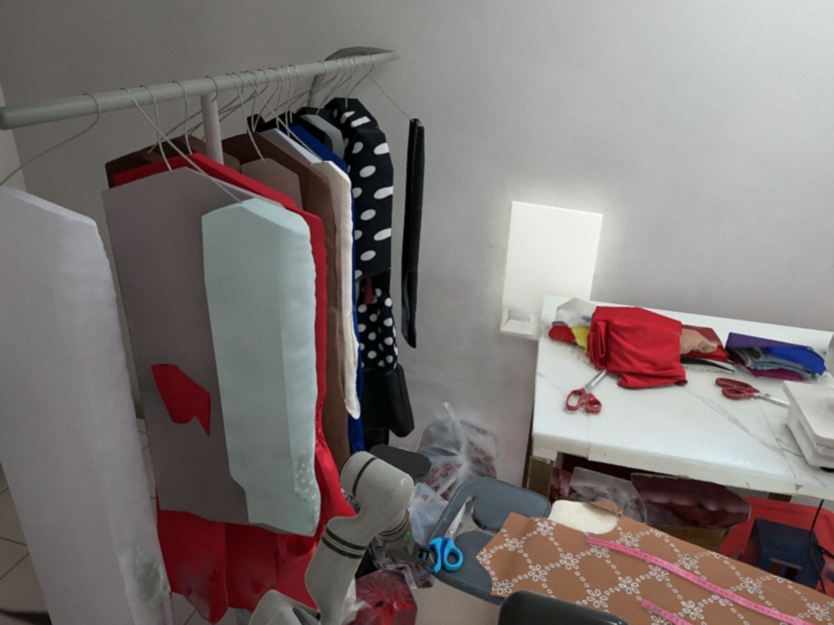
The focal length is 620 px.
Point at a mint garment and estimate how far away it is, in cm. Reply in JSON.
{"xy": [281, 269], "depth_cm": 86.2}
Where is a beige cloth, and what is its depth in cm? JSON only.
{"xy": [691, 342], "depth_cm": 164.5}
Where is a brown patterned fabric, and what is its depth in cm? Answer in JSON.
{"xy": [599, 573], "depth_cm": 110.1}
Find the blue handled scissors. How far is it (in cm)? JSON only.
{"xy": [444, 549], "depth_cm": 113.5}
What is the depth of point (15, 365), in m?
1.002
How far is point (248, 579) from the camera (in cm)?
130.3
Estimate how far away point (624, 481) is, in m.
1.607
